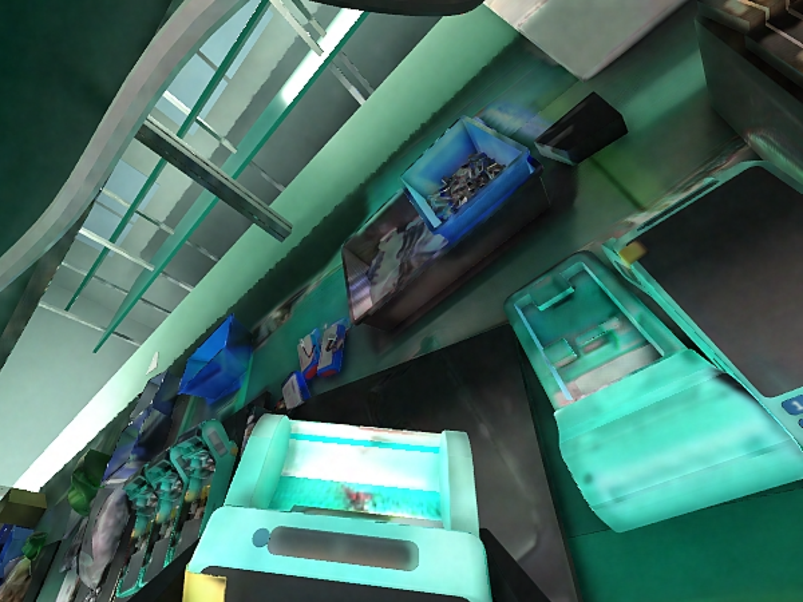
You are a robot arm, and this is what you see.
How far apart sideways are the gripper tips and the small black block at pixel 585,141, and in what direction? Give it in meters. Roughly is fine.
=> right 0.20
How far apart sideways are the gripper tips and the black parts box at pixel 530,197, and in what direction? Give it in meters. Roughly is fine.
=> right 0.15
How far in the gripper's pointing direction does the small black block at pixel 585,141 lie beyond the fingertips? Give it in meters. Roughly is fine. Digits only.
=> 0.29
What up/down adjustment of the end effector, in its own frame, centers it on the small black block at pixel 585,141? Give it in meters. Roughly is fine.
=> up 0.14
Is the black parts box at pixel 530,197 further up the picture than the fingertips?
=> yes
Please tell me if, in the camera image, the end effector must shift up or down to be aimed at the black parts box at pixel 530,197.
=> up
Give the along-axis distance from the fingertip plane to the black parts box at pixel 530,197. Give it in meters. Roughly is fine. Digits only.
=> 0.27
